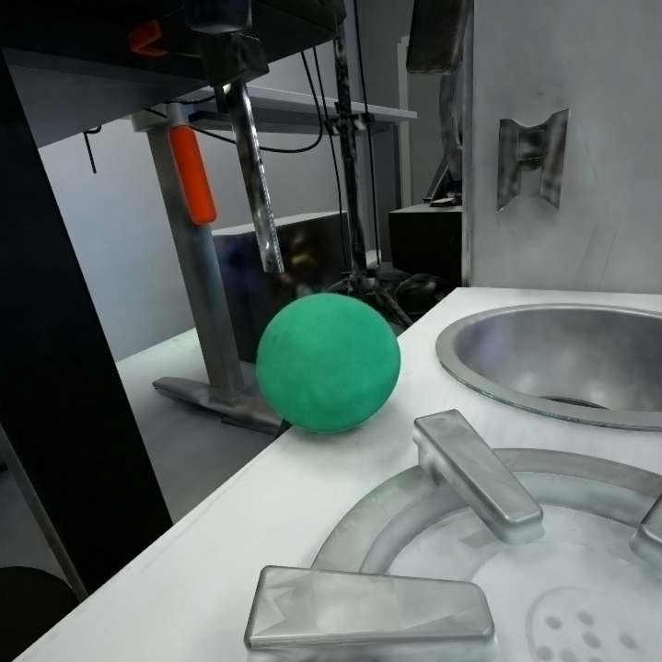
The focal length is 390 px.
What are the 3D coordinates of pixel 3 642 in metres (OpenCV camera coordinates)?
(-0.419, 0.398, 0.496)

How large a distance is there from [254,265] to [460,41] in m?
1.172

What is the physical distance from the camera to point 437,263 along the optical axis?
149.8 centimetres

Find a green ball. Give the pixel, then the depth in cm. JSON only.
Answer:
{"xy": [316, 358], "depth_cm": 15.4}

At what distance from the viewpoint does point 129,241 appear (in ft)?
5.176

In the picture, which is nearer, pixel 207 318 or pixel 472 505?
pixel 472 505

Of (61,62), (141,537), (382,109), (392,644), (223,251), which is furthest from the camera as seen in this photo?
(382,109)

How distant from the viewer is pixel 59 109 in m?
0.517

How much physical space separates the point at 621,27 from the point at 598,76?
28mm

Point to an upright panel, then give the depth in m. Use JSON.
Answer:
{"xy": [460, 168], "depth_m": 0.376}

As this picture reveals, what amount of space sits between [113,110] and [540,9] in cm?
53.3

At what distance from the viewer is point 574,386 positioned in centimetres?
28.3

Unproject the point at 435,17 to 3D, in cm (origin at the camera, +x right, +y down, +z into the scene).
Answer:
(3.9, -11.7, 14.9)

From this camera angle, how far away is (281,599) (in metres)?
0.080

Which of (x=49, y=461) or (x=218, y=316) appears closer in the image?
(x=49, y=461)

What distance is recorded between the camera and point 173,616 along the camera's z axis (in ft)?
0.349

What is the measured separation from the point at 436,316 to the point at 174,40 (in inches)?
10.65

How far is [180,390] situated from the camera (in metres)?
1.171

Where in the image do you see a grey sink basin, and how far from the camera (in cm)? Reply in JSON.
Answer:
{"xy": [568, 341], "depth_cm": 29.3}

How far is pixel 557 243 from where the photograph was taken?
328mm
